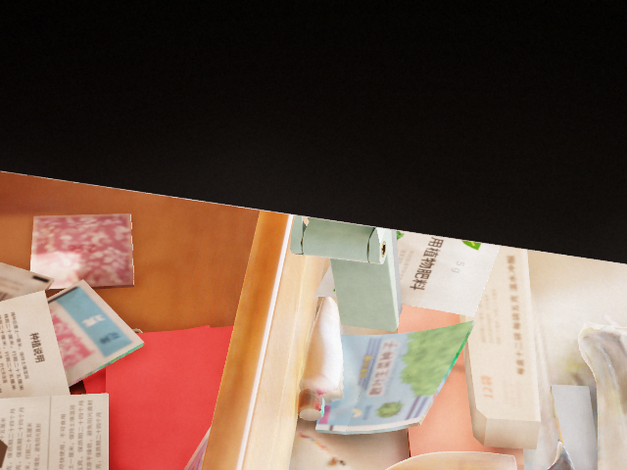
closer: the surface at (415, 125) or the small pink sachet seen at (87, 239): The surface at (415, 125)
depth of the blue packet seen at (400, 384): 750 mm
the surface at (320, 362) depth (from camera): 763 mm
